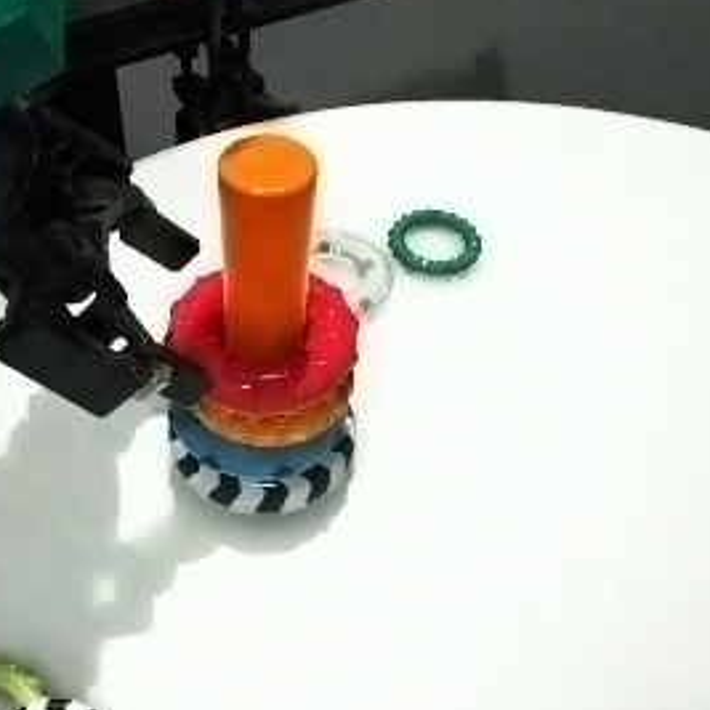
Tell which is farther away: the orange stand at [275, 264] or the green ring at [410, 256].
green ring
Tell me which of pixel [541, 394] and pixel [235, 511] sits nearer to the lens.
pixel [235, 511]
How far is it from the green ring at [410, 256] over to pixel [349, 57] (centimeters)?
151.8
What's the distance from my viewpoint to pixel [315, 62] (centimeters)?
202.1
